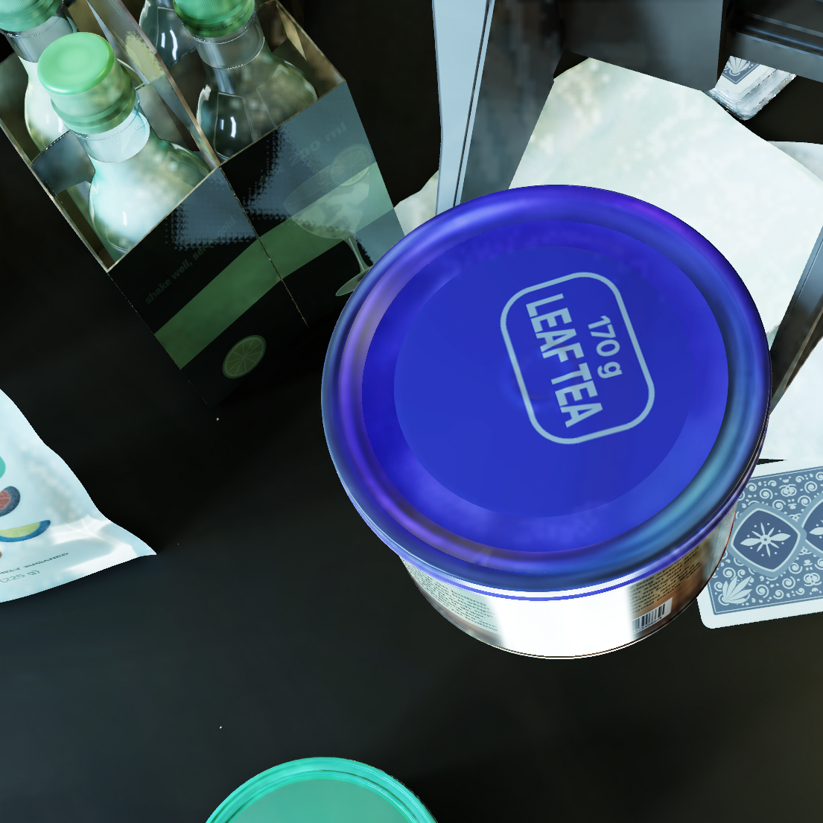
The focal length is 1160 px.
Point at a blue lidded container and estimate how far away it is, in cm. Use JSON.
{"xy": [461, 360], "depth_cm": 23.0}
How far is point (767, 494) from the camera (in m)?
0.46
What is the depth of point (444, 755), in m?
0.43
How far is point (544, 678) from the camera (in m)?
0.44
